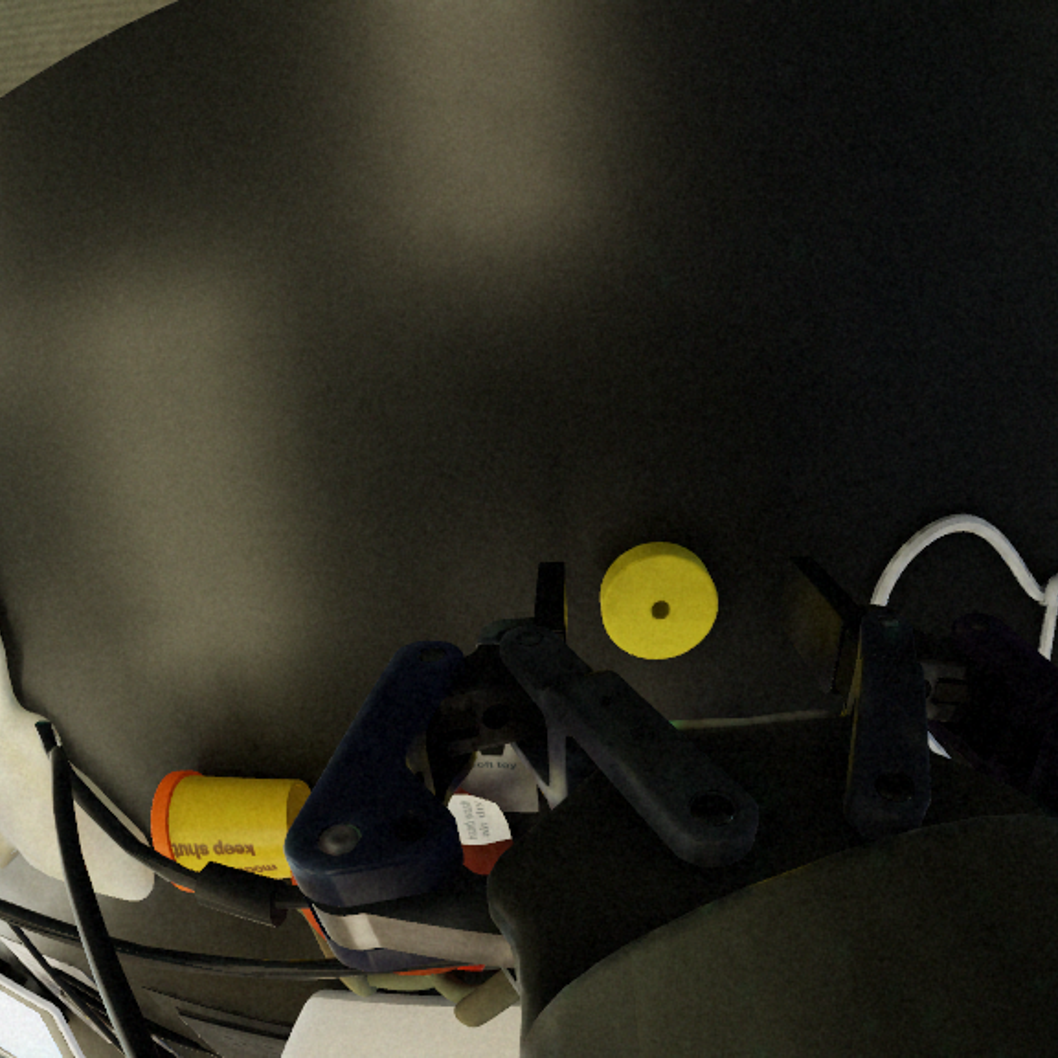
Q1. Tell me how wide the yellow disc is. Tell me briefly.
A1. The yellow disc has a width of 3.4 cm.

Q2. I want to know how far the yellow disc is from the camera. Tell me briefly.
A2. The depth of the yellow disc is 17.8 cm.

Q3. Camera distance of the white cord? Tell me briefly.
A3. The estimated depth of the white cord from the camera is 17.3 cm.

